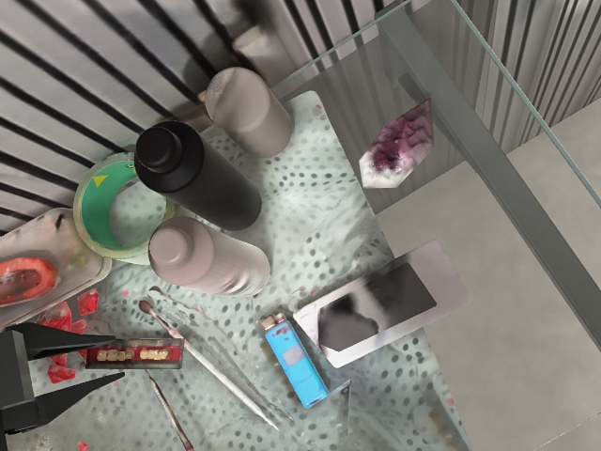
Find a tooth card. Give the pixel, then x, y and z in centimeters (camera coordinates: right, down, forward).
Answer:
(128, 358), at (-14.4, 11.1, 51.1)

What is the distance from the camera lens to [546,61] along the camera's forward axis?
88.4 cm

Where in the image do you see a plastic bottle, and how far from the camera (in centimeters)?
(190, 241), 37.3 centimeters

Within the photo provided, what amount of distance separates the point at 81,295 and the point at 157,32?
246mm

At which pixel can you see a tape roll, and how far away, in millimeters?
(109,181), 529 millimeters

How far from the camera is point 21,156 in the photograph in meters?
0.463

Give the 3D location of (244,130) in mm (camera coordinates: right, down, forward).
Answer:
(-42, -72, 460)

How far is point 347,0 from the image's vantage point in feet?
1.642

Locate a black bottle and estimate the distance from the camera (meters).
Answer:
(159, 149), 0.359 meters

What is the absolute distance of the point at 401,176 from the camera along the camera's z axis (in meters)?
0.488

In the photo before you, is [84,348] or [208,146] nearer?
[208,146]

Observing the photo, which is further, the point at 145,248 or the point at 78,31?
the point at 145,248

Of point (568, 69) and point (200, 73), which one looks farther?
point (568, 69)

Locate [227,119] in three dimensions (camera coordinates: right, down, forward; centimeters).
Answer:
(-5.5, -8.0, 46.3)

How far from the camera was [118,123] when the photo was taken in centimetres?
49.0

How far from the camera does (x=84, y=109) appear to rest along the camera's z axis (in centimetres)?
45.2

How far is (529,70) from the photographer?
0.883 metres

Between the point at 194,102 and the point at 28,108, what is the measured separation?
0.140m

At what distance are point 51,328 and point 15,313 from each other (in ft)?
0.271

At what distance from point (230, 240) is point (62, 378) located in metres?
0.221

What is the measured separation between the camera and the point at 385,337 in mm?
472
